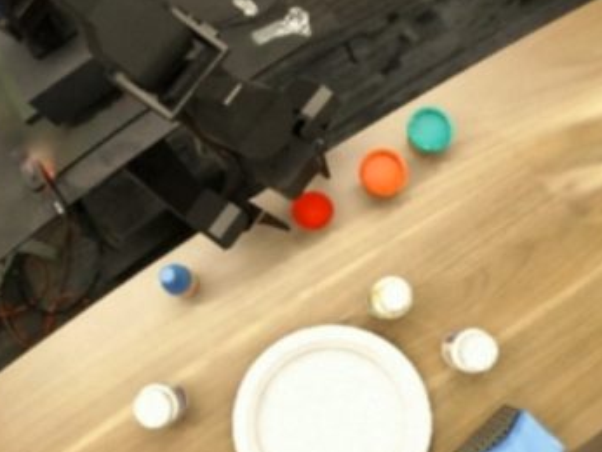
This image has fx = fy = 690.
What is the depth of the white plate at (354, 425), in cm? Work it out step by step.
Real size: about 21.8 cm
Edge pixels: (233, 423), (431, 423)
Size in pixels = 431 - 233 = 198 px
Distance = focal length * real size / size in pixels = 690 * 21.8 / 198 = 76.0 cm
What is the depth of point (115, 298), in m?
0.762
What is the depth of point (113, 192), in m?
1.814
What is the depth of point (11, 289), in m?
1.800
